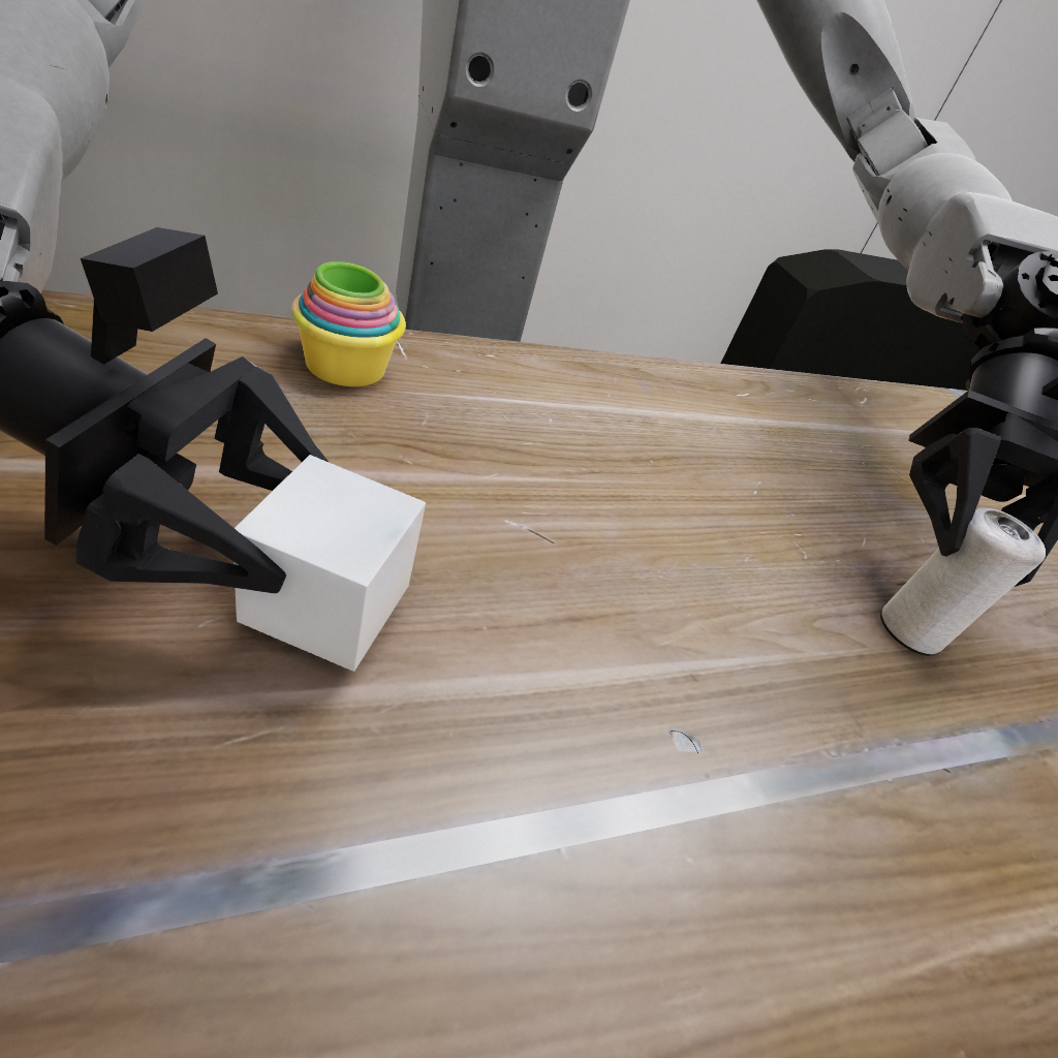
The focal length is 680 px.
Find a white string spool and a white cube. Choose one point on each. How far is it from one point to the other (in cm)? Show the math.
White string spool: at (971, 591), depth ~ 43.6 cm
White cube: at (332, 602), depth ~ 30.9 cm
Difference in the image plane ~ 37.6 cm
Depth difference = 43.6 - 30.9 = 12.7 cm
Straight-line distance = sqrt(difference in the image plane**2 + depth difference**2) = sqrt(37.6**2 + 12.7**2) = 39.7 cm
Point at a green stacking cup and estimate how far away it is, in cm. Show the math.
Pixel: (338, 272)
Opposite edges: (315, 273), (384, 286)
Apparent span = sqrt((384 - 315)**2 + (286 - 273)**2) = 70 px
True span ~ 5.1 cm
Distance from the camera = focal length * true span / apparent span = 680 * 5.1 / 70 = 49.5 cm
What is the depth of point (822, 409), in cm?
74.0
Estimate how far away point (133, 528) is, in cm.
29.2
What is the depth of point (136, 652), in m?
0.33
